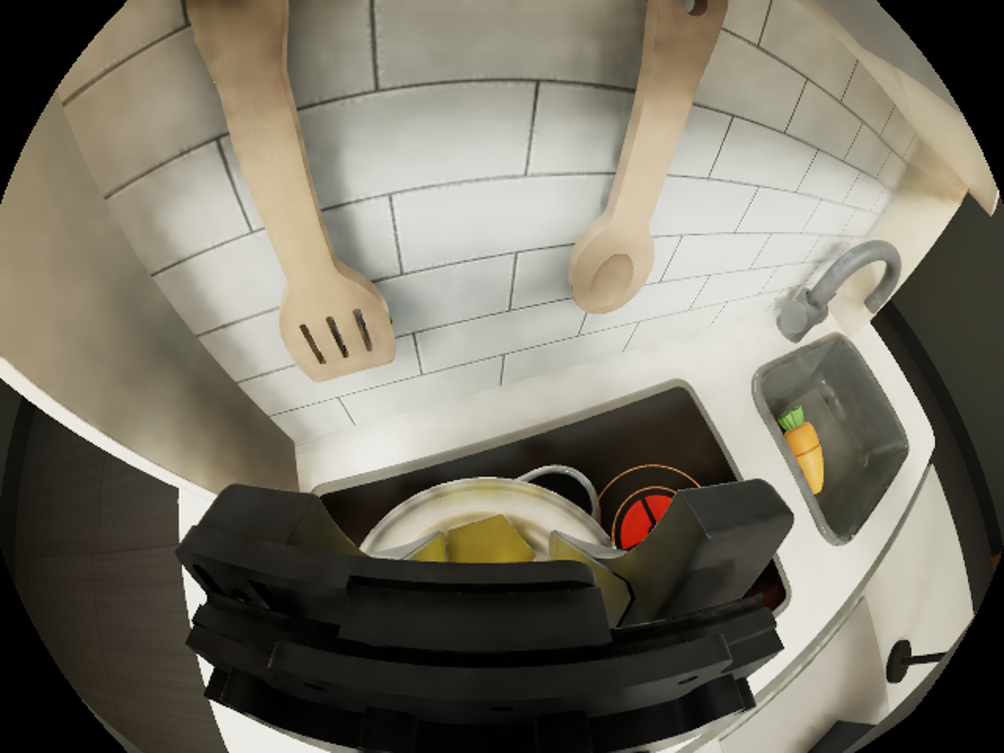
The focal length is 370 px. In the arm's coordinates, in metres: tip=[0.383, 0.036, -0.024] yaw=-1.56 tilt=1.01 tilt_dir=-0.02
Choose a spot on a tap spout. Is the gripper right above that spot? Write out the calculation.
Tap spout: at (882, 289)
Going straight down, the gripper lands at: (493, 547)
Error right in the image ≈ 0.410 m
Error up in the image ≈ 0.173 m
Image right, in the arm's axes = (cos(yaw), sin(yaw)) = (cos(-1.56), sin(-1.56)) = (0.011, -1.000)
Image up, in the arm's axes = (-sin(yaw), cos(yaw)) = (1.000, 0.011)
Move = error right × image right + error up × image up = 0.410 × (0.011, -1.000) + 0.173 × (1.000, 0.011) = (0.178, -0.408) m
New position = tip + move = (0.383, 0.036) + (0.178, -0.408) = (0.561, -0.372) m
Distance to move = √(0.178² + (-0.408)²) = 0.445 m
Lined up (within 0.02 m)? 0.445 ≥ 0.02, so no
